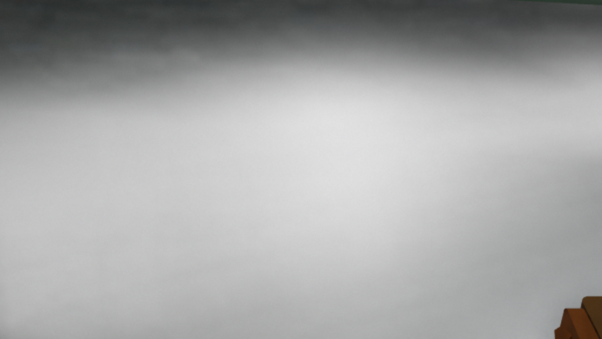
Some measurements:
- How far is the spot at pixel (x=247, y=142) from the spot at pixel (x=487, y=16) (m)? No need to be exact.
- 0.05 m
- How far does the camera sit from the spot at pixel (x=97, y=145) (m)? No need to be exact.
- 0.13 m
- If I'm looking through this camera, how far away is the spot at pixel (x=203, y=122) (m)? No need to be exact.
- 0.14 m
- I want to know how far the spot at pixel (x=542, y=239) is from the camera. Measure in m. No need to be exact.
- 0.13 m
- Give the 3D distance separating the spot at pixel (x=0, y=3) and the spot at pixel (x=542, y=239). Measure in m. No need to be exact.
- 0.10 m
